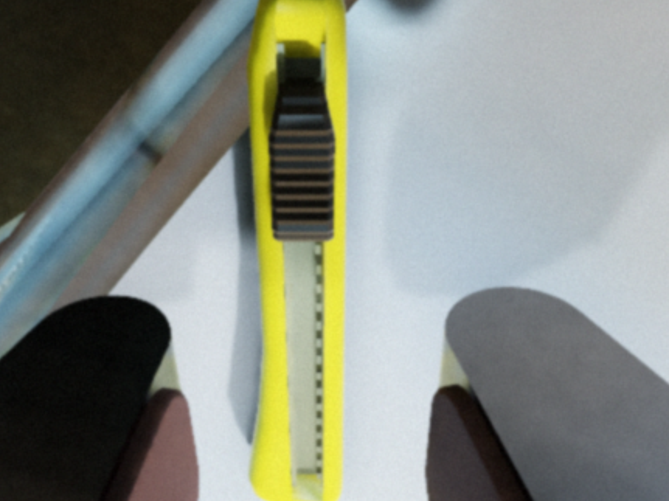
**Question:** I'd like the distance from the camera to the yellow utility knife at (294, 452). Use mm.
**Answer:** around 168 mm

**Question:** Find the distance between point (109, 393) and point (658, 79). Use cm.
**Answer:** around 9.9 cm

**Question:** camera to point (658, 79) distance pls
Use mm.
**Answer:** around 131 mm

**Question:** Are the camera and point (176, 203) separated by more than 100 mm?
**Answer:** yes

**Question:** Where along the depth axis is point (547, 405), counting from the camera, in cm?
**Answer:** around 9.8 cm

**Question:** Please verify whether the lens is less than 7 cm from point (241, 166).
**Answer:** no

